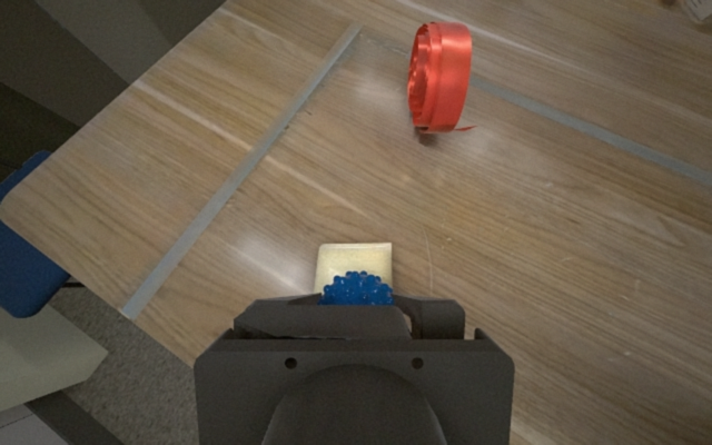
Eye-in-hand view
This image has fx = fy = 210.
In this photo, of pixel column 656, row 141 and pixel column 87, row 409, the more distant one is pixel column 87, row 409.
Ranking pixel column 80, row 131 and pixel column 218, row 3 by depth, the farther comes out as pixel column 218, row 3.
Pixel column 87, row 409 and pixel column 656, row 141 sit about 190.2 cm from each other.
The camera depth at pixel column 545, row 435 is 18.8 cm.
